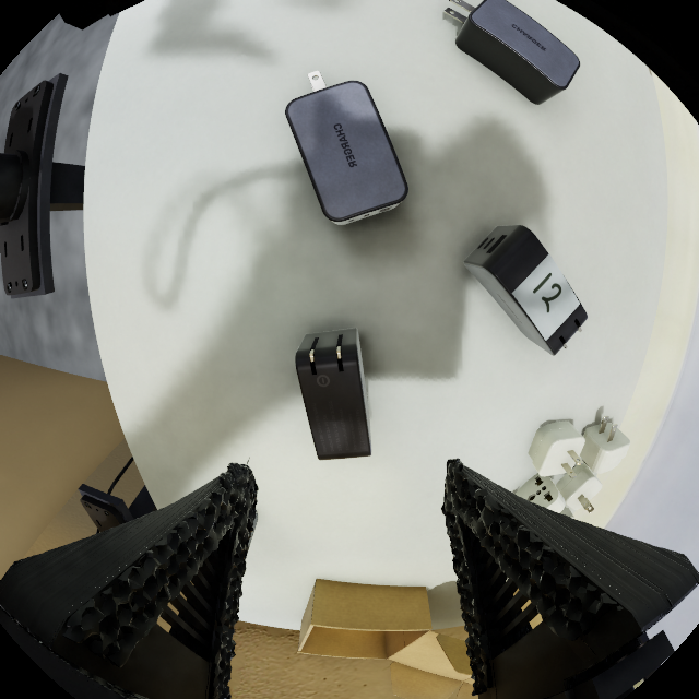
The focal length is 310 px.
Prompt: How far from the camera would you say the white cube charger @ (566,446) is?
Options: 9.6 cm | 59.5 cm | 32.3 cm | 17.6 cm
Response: 17.6 cm

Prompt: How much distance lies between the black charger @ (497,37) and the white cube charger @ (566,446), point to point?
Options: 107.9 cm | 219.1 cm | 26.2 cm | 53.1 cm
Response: 26.2 cm

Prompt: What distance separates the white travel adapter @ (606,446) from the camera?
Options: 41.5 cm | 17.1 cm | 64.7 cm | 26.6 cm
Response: 17.1 cm

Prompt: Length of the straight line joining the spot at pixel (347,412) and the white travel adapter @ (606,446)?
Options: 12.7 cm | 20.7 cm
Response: 20.7 cm

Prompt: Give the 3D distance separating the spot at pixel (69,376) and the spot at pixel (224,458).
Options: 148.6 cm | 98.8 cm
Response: 148.6 cm

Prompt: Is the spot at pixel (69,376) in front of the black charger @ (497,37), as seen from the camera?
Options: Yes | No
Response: No

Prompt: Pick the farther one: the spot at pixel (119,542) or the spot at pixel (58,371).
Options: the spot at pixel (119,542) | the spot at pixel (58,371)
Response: the spot at pixel (58,371)

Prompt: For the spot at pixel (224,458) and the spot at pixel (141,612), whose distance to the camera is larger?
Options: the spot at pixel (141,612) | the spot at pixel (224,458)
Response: the spot at pixel (224,458)

